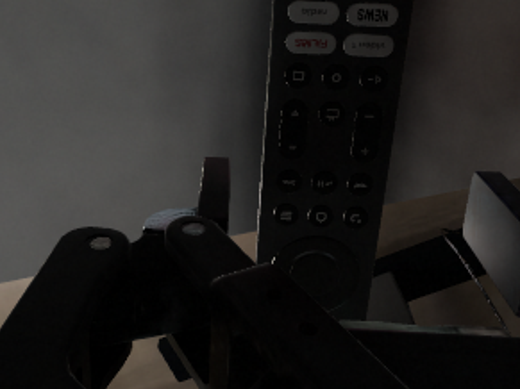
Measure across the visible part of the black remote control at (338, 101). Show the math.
Real size ≈ 3.9 cm
Opposite edges: (266, 90), (398, 110)
Size in the image = √((398 − 266)² + (110 − 90)²) = 134 px
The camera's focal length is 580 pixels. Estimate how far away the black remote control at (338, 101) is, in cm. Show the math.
Distance from the camera = focal length × real size / size in the image = 580 × 3.9 / 134 = 16.9 cm
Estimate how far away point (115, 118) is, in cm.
18.9
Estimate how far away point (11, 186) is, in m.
0.198
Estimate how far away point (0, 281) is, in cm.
21.1
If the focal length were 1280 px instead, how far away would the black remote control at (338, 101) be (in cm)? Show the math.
Distance from the camera = focal length × real size / size in the image = 1280 × 3.9 / 134 = 37.3 cm
